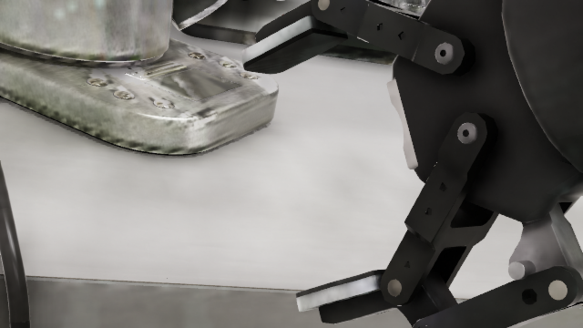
Prompt: How much further away from here is the point at x=83, y=91 than the point at x=512, y=129?
Response: The range offset of the point at x=83, y=91 beyond the point at x=512, y=129 is 0.288 m.

Prompt: Please report how much more distance separates the camera from the point at x=191, y=97 than from the point at x=301, y=254.
Response: Subtracting the depth of the point at x=301, y=254 from that of the point at x=191, y=97 gives 0.110 m.

Prompt: what depth is the point at x=87, y=316 at
Response: The distance from the camera to the point at x=87, y=316 is 0.434 m.

Prompt: I'd like to know the distance between the point at x=87, y=316 and the point at x=256, y=271.
Response: The estimated distance from the point at x=256, y=271 to the point at x=87, y=316 is 0.083 m.

